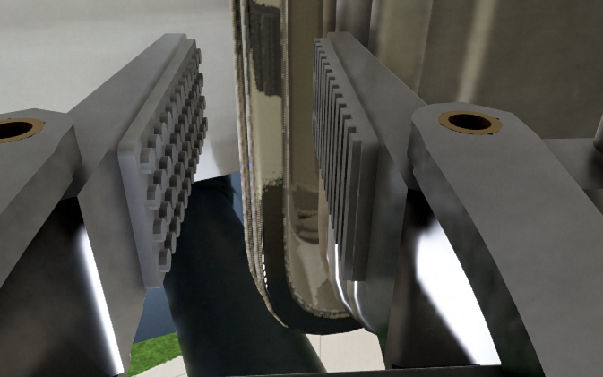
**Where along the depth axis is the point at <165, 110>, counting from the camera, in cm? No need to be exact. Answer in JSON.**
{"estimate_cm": 7}

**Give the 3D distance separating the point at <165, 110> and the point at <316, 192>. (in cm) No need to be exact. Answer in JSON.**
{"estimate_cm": 11}

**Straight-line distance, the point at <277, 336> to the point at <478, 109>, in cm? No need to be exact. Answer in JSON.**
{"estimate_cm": 52}

